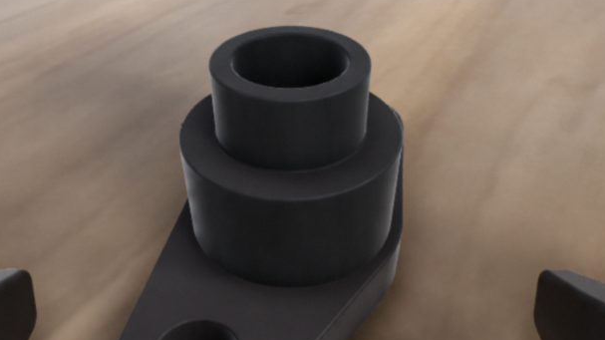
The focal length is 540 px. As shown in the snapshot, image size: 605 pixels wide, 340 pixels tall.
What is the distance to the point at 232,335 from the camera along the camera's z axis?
0.10 m

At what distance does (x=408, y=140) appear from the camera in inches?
6.47

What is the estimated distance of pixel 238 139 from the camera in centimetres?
9.4

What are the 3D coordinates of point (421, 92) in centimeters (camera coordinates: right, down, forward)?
(4.1, -2.7, 18.7)

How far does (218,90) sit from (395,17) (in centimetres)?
16.6

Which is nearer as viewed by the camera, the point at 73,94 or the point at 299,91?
the point at 299,91

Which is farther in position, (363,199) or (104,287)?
(104,287)

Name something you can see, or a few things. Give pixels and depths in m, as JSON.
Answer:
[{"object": "black holder", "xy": [279, 102], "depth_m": 0.086}]

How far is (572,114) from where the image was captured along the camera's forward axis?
176 mm

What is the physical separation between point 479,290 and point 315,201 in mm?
52

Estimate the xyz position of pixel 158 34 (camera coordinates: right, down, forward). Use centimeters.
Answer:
(-6.0, -5.7, 22.4)

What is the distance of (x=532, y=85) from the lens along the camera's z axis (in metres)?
0.19

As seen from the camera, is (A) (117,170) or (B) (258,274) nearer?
(B) (258,274)

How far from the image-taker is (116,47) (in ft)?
0.70

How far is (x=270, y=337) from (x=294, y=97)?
0.138 feet

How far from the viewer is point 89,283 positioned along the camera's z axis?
0.12 meters

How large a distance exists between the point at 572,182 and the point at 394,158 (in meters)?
0.08

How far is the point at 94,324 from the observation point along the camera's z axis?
4.40 inches
